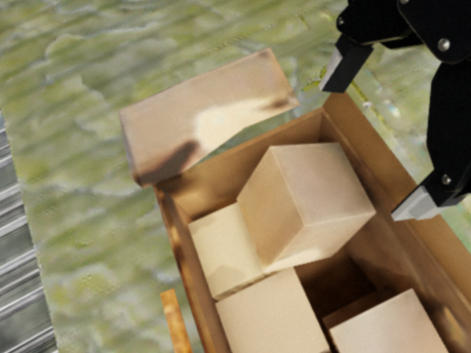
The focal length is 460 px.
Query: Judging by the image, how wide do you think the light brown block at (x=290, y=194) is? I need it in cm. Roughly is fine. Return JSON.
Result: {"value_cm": 8}
